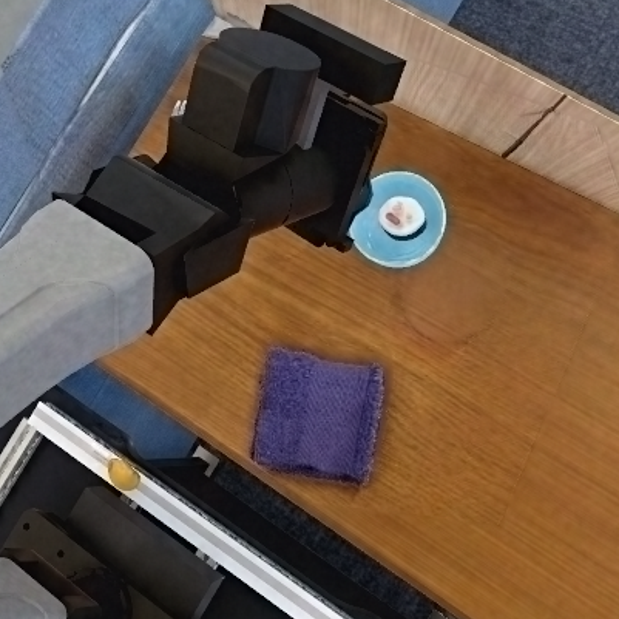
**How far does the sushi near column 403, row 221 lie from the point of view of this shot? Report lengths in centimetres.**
60.4

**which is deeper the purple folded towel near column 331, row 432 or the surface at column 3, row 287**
purple folded towel near column 331, row 432

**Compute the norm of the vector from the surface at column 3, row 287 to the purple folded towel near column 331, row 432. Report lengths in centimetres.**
38.1

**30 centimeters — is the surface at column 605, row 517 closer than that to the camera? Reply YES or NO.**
NO

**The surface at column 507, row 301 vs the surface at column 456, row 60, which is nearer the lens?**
surface at column 456, row 60

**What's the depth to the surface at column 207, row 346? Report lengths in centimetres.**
72.3

